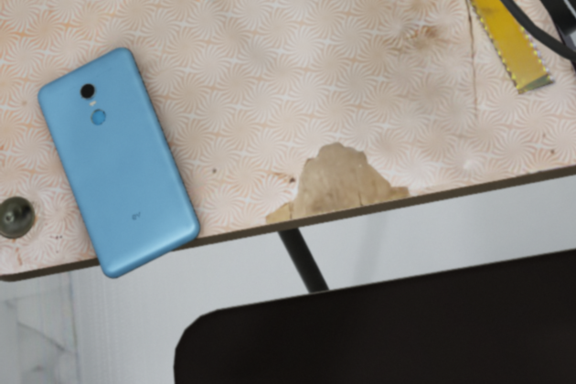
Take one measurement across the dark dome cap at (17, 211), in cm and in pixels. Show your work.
Physical span ≈ 2.9 cm
Opposite edges: (17, 196), (17, 238)
Span in the image = 238 - 196 = 42 px
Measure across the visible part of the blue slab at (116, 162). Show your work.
Physical span ≈ 7.5 cm
Opposite edges: (68, 182), (168, 142)
Span in the image = sqrt((168 - 68)^2 + (182 - 142)^2) = 108 px
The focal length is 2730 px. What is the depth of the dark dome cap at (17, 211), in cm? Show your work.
Depth = focal length * physical span / span in the image = 2730 * 2.9 / 42 = 188.5 cm
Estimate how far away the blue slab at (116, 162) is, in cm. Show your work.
Depth = focal length * physical span / span in the image = 2730 * 7.5 / 108 = 189.6 cm
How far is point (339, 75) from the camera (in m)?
1.846
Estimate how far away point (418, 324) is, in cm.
205.1
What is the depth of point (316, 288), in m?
2.470
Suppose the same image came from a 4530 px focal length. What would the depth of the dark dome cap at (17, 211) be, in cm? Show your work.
Depth = focal length * physical span / span in the image = 4530 * 2.9 / 42 = 312.8 cm
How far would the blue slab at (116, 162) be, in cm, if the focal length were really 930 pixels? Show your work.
Depth = focal length * physical span / span in the image = 930 * 7.5 / 108 = 64.6 cm
